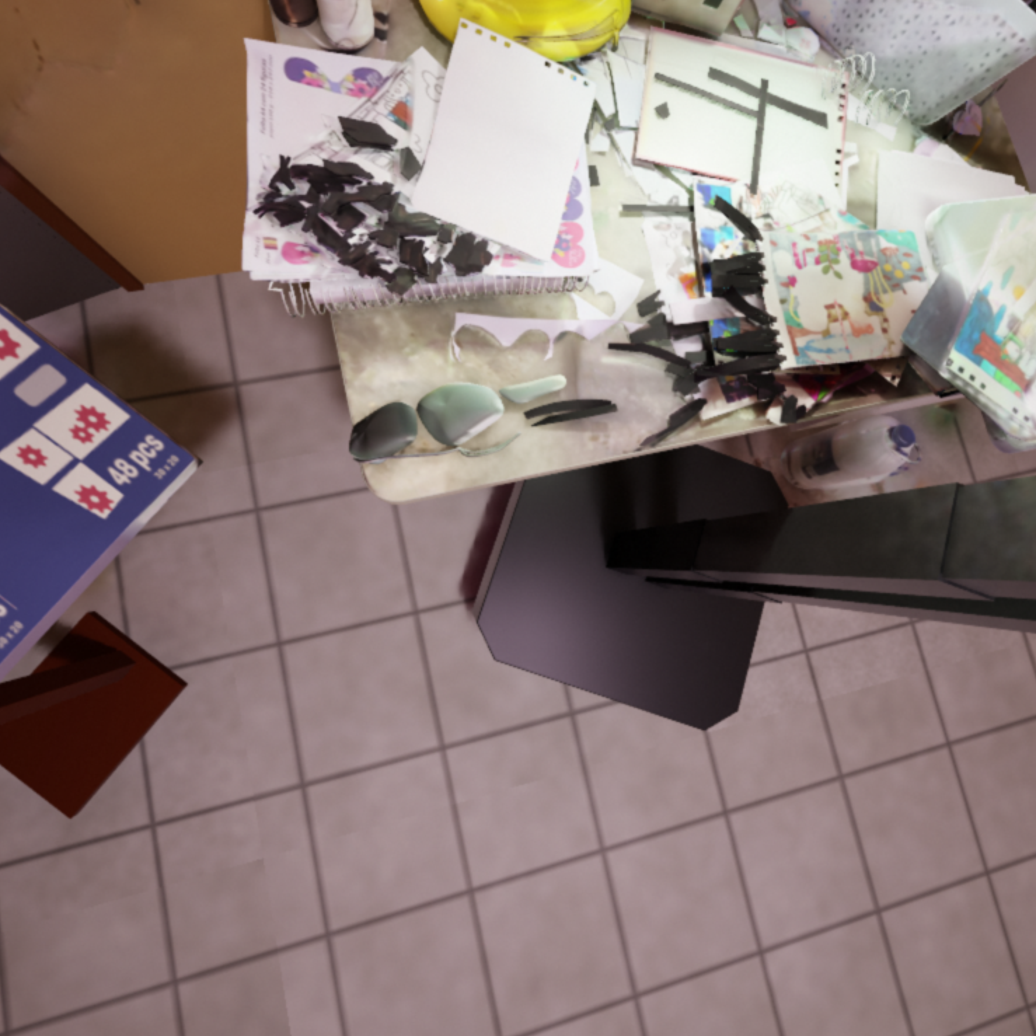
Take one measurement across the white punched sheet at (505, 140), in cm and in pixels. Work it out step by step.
Real size ≈ 13.3 cm
Endpoints: (434, 121), (575, 159)
Size in the image = √((575 - 434)² + (159 - 121)²) = 146 px
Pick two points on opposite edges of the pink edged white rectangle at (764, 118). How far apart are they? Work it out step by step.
Real size ≈ 22.6 cm
Endpoints: (642, 92), (845, 136)
Size in the image = √((845 - 642)² + (136 - 92)²) = 208 px
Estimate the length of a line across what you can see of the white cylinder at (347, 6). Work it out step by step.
Real size ≈ 5.0 cm
Endpoints: (318, 12), (371, 3)
Size in the image = √((371 - 318)² + (12 - 3)²) = 54 px
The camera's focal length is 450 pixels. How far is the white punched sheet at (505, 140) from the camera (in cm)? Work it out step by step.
Distance = focal length · real size / size in the image = 450 · 13.3 / 146 = 41.0 cm
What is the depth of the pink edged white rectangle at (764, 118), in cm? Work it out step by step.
Distance = focal length · real size / size in the image = 450 · 22.6 / 208 = 48.9 cm
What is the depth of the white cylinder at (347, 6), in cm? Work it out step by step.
Distance = focal length · real size / size in the image = 450 · 5.0 / 54 = 41.7 cm
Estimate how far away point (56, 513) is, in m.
0.457
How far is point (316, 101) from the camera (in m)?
0.405
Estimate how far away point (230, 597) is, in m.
1.128
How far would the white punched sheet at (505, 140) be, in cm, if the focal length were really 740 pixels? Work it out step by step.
Distance = focal length · real size / size in the image = 740 · 13.3 / 146 = 67.4 cm
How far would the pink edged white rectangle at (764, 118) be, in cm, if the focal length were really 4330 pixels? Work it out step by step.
Distance = focal length · real size / size in the image = 4330 · 22.6 / 208 = 470.5 cm
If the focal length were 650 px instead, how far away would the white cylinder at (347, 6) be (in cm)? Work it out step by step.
Distance = focal length · real size / size in the image = 650 · 5.0 / 54 = 60.2 cm
